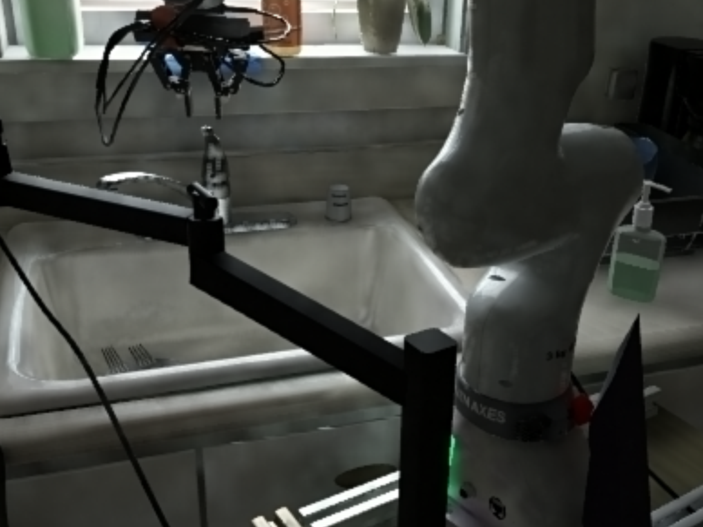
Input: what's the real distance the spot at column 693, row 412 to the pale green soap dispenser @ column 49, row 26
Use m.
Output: 1.11
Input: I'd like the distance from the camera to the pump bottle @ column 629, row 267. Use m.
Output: 1.22
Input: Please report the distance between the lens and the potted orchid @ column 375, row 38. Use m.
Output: 1.50
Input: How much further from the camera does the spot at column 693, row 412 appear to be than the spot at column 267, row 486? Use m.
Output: 0.16
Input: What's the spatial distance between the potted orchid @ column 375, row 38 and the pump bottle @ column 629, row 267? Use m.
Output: 0.60
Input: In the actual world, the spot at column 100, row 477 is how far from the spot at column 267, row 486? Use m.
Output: 0.19
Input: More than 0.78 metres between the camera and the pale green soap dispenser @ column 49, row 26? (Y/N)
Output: Y.
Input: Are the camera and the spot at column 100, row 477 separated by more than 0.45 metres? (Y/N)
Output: Y.
